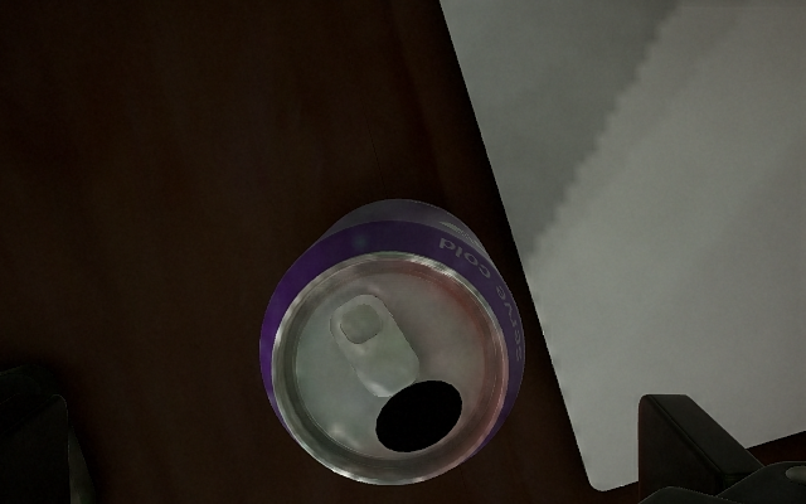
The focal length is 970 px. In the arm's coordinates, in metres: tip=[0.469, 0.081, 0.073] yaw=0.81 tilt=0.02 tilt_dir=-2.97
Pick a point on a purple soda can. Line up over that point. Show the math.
Purple soda can: at (344, 348)
Spot straight below the gripper: (374, 348)
Error right in the picture ≈ -0.007 m
Error up in the picture ≈ 0.000 m
Picture right, in the arm's axes = (cos(yaw), sin(yaw)) = (cos(0.81), sin(0.81)) = (0.689, 0.724)
Picture up, in the arm's axes = (-sin(yaw), cos(yaw)) = (-0.724, 0.689)
Move = error right * picture right + error up * picture up = -0.007 * (0.689, 0.724) + 0.000 * (-0.724, 0.689) = (-0.005, -0.005) m
Target = tip + move = (0.469, 0.081) + (-0.005, -0.005) = (0.464, 0.076) m
Distance to move = sqrt((-0.005)^2 + (-0.005)^2) = 0.007 m
Already lined up (within 0.02 m)? 0.007 < 0.02, so yes
